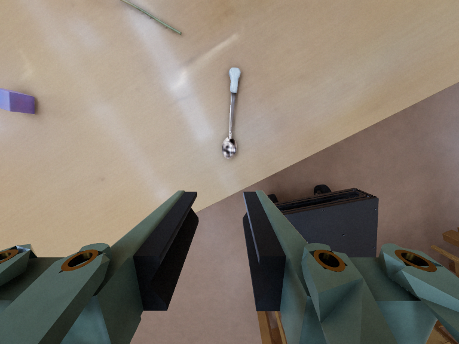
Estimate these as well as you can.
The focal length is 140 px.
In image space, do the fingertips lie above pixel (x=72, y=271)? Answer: yes
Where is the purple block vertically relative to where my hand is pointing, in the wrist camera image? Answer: up: 92 millimetres
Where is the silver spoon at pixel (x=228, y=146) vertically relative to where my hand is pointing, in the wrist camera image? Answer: up: 25 millimetres
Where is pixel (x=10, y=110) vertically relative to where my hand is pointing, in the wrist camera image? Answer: up: 83 millimetres
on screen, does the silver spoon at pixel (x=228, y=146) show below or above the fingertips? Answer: above
